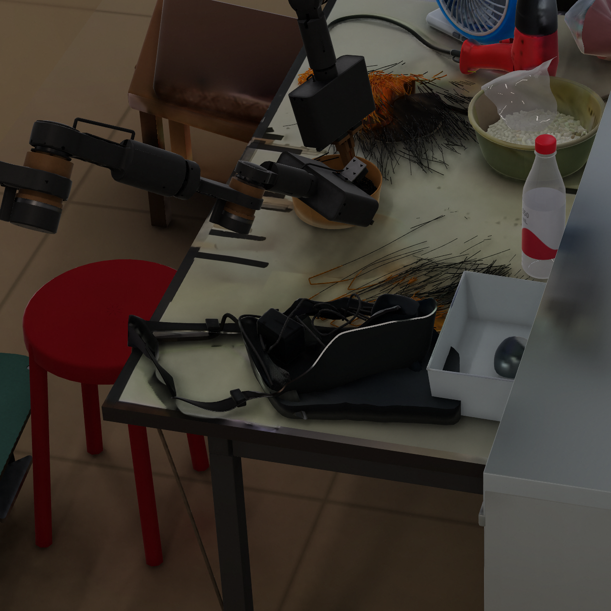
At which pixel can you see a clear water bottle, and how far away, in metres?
[541, 237], 3.269 metres

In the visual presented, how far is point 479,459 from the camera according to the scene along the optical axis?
9.861ft

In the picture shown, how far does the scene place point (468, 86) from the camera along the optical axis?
376.4cm

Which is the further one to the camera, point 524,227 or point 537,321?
point 524,227

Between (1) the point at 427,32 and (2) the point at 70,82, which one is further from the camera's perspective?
(2) the point at 70,82

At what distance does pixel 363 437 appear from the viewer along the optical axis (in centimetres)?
305.2

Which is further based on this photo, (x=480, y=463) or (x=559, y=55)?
(x=559, y=55)

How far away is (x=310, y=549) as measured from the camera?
396.1cm

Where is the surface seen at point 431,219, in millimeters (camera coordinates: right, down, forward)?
(192, -132, 3458)

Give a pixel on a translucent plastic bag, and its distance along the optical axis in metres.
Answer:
[518, 109], 3.575 metres

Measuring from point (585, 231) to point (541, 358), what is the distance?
0.928 ft

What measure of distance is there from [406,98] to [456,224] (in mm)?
315

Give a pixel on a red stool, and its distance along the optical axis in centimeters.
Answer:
(70, 345), 373.8 centimeters

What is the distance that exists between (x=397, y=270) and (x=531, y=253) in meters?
0.20

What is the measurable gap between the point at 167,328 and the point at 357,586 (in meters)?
0.84

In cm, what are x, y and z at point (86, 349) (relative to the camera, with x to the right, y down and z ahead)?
(-36.2, 7.2, 372.8)

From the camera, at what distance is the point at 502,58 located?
3.68 meters

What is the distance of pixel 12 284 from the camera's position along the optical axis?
4636mm

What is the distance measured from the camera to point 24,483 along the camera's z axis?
4.14 meters

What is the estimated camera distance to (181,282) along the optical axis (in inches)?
132.16
